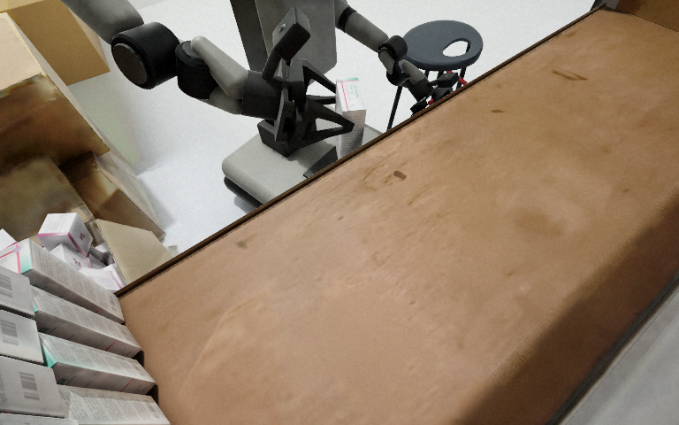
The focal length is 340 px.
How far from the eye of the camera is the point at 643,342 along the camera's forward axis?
299 millimetres

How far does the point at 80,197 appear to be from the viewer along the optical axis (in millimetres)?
894

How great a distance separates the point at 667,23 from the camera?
54.6 cm

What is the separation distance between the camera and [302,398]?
0.907 feet

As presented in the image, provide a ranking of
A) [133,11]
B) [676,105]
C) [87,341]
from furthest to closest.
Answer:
[676,105], [133,11], [87,341]

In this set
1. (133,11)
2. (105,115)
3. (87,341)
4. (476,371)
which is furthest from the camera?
(105,115)

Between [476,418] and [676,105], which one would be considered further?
[676,105]

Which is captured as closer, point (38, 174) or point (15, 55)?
point (15, 55)

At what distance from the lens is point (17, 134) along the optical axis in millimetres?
824

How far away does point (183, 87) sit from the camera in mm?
422

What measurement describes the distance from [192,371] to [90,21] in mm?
397

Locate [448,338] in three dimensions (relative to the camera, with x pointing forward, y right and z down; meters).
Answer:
(0.297, 0.097, 0.111)

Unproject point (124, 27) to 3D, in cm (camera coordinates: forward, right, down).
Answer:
(38.6, -24.7, -21.3)

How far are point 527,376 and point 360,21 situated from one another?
919 millimetres

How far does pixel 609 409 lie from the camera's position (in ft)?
0.808

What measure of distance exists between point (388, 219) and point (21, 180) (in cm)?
100.5

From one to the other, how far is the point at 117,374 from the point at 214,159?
128.7 centimetres

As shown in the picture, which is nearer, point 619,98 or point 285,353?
point 285,353

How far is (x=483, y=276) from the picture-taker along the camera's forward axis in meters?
0.328

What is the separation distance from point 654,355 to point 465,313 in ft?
0.457

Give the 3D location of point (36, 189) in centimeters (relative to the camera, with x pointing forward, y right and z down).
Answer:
(86.7, -78.2, -5.8)

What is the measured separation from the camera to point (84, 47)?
5.571 feet

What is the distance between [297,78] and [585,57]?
0.446m
